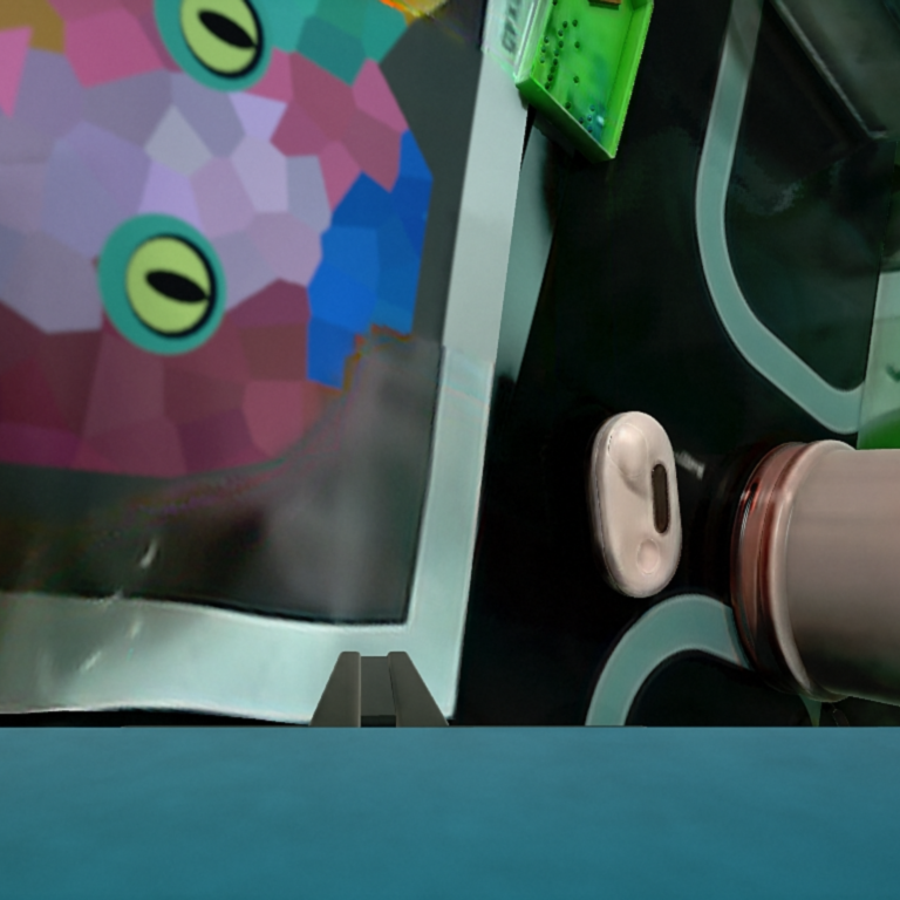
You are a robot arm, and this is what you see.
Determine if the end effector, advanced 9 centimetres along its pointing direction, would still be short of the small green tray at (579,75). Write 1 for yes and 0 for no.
1
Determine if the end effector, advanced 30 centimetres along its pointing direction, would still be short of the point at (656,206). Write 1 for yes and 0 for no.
0
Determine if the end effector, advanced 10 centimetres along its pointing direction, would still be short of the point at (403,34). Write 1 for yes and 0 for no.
0
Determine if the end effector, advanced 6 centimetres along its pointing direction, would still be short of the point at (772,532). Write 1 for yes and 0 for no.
1
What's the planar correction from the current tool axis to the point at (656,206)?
To line the gripper up with the point at (656,206) in its own frame, it should move 4.6 inches to the right and 6.2 inches up.
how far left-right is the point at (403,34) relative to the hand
Roughly 0.4 inches to the right for the point at (403,34).
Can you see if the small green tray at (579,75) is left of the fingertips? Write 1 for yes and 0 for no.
0
